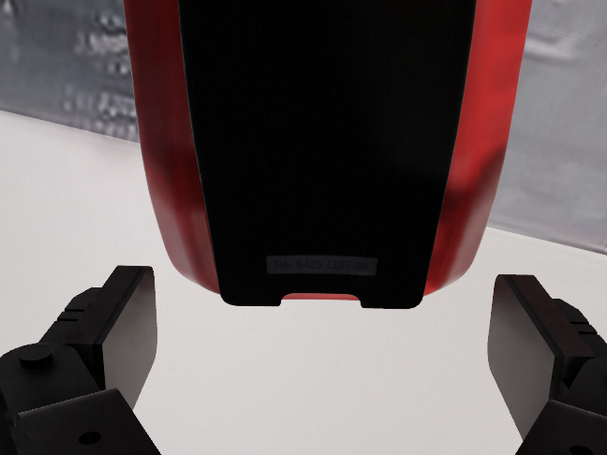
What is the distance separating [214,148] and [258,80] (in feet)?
0.056

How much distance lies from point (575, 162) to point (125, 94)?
0.170m

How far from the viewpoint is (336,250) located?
15.1 centimetres

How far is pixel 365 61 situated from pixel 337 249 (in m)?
0.043

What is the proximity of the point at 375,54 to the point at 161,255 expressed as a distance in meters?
0.201

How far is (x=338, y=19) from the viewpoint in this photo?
0.120 metres

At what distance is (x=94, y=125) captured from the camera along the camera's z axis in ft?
0.851

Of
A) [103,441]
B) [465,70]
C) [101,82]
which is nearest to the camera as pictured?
[103,441]

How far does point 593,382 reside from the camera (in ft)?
0.341

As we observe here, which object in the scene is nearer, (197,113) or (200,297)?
(197,113)

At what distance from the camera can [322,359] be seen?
0.360m

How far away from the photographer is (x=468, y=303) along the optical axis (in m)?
0.331

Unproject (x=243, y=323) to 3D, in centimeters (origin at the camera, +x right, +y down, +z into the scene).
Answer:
(-2.9, 4.6, 34.0)

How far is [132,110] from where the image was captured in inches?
10.03

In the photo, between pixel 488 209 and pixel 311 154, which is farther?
pixel 488 209

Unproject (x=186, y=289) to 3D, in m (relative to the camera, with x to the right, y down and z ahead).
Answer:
(-0.053, 0.028, 0.323)

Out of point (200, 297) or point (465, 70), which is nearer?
point (465, 70)

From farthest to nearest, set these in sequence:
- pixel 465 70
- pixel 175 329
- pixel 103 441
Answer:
pixel 175 329 > pixel 465 70 > pixel 103 441

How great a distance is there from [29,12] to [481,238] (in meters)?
0.160

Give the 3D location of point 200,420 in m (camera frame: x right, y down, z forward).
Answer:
(-0.058, 0.109, 0.401)

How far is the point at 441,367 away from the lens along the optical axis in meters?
0.366

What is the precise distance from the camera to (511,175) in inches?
10.92

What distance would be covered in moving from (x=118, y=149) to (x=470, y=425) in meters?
0.258
